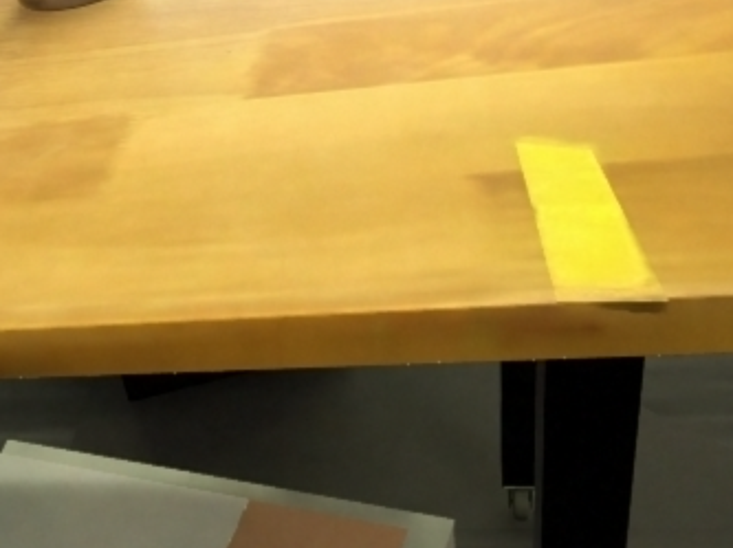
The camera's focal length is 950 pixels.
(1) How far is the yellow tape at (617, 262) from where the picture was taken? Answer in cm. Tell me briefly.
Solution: 28.2cm or so.
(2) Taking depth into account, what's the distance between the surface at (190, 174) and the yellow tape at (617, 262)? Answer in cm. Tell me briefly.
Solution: Around 15.1cm.
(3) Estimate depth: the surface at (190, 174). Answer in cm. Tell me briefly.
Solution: Depth: 34.5cm.
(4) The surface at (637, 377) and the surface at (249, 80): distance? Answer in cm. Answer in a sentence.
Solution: I'd say 21.1cm.
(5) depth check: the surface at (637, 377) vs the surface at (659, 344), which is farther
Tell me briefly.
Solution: Probably the surface at (637, 377).
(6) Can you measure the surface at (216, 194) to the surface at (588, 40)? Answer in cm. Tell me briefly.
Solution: Approximately 17.4cm.
